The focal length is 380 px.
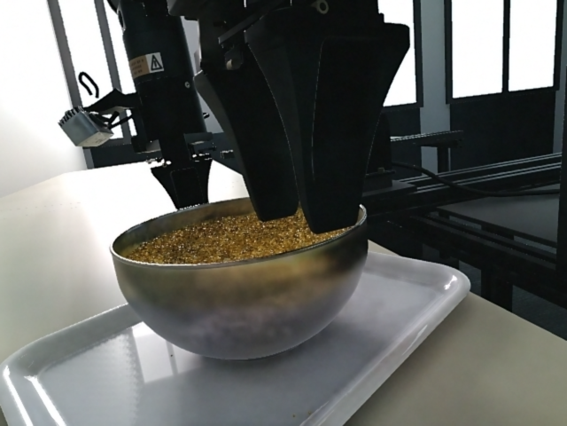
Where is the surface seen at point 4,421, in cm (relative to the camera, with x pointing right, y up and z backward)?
(-14.3, -10.7, -19.6)

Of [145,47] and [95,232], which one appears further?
[95,232]

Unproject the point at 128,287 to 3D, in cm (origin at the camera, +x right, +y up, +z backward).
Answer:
(-7.5, -3.6, -18.4)

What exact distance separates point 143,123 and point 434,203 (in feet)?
1.232

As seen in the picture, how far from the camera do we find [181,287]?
0.164 meters

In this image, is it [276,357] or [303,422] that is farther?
[276,357]

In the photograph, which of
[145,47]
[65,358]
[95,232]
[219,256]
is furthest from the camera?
[95,232]

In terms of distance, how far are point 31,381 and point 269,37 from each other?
230 mm

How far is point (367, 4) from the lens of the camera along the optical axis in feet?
0.386

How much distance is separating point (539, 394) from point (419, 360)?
2.11 inches

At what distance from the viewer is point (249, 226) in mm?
267

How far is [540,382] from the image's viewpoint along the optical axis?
0.585 feet

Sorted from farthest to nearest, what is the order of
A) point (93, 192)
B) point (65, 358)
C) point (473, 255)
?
point (93, 192)
point (473, 255)
point (65, 358)

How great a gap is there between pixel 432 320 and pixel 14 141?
162.7 centimetres

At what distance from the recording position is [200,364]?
217 mm

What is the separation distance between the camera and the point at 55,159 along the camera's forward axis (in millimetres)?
1862

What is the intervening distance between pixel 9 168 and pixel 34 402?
140.0 cm

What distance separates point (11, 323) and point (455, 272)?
34.7 centimetres

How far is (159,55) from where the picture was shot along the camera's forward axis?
0.331m

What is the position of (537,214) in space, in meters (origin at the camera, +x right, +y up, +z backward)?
(0.284, -0.001, -0.426)

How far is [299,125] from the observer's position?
12.4cm

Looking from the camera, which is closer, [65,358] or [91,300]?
[65,358]

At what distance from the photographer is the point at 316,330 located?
19.6cm
